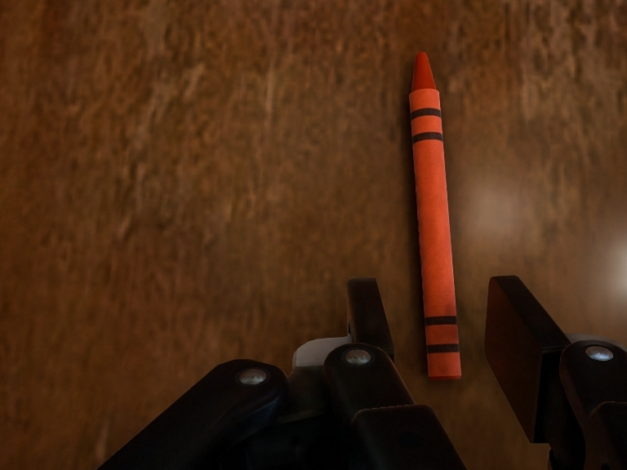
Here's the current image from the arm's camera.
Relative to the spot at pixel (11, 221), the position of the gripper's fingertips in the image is lower.
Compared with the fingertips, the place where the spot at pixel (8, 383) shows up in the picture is lower.
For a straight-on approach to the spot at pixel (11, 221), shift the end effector 4 inches left and 1 inch up.
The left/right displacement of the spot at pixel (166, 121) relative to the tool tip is 3 inches left.
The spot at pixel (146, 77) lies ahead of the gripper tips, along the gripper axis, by 2 inches.
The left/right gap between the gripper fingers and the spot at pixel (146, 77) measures 3 inches left.
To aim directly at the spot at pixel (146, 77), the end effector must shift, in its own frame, up.
